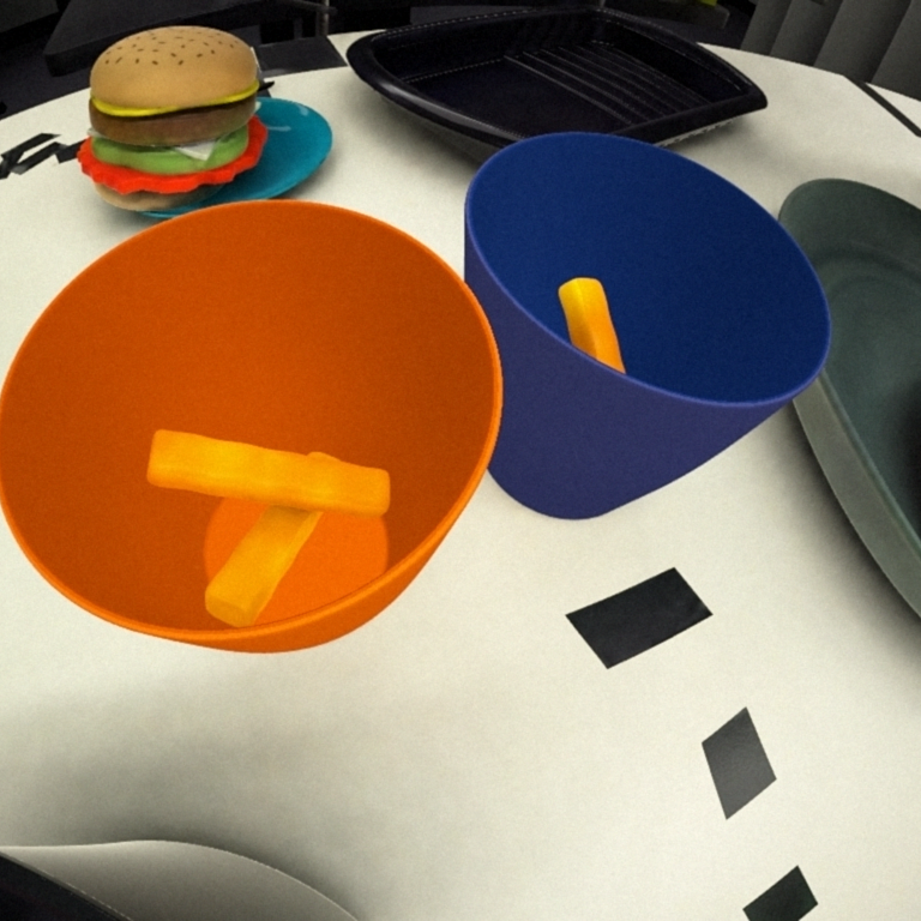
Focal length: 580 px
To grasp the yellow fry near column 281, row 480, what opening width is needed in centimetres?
1.2
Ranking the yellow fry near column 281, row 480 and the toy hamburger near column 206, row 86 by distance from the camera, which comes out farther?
toy hamburger
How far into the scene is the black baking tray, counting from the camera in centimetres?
31.5
